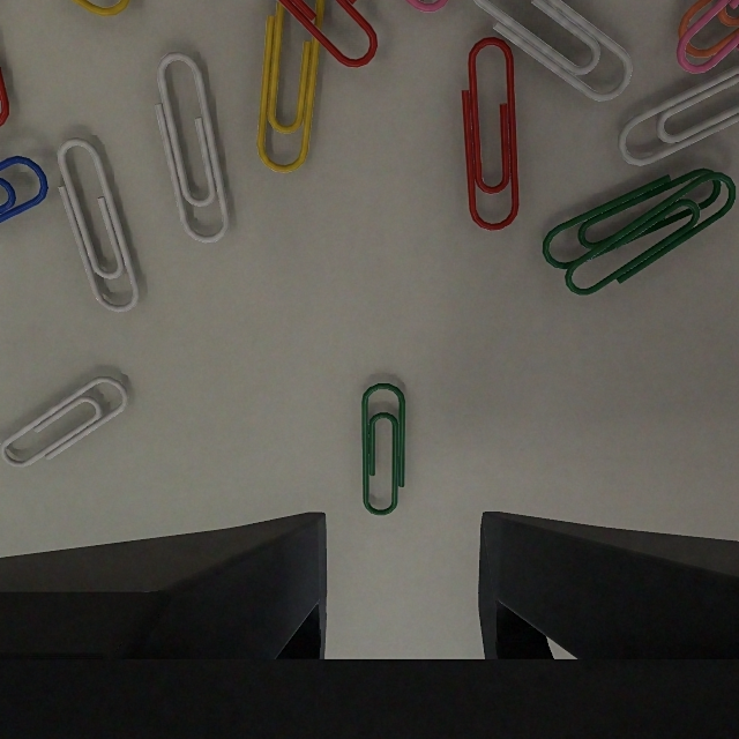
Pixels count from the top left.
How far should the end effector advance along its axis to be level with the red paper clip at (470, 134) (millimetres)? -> roughly 19 millimetres
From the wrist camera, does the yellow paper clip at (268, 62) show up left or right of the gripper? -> left
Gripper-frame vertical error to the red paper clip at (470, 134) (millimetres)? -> 56 millimetres up
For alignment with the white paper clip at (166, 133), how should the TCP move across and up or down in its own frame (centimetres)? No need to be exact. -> 3 centimetres to the left; 6 centimetres up
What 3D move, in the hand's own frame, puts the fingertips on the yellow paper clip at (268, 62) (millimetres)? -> 18 millimetres to the left; 65 millimetres up; 17 millimetres forward
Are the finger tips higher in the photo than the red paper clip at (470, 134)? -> no
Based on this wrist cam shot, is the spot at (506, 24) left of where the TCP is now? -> no
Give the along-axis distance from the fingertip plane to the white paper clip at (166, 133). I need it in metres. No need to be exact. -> roughly 0.02 metres
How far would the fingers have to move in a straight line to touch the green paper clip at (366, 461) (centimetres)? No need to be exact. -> roughly 3 centimetres
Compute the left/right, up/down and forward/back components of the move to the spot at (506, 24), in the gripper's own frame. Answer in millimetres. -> 13 millimetres to the right; 70 millimetres up; 14 millimetres forward
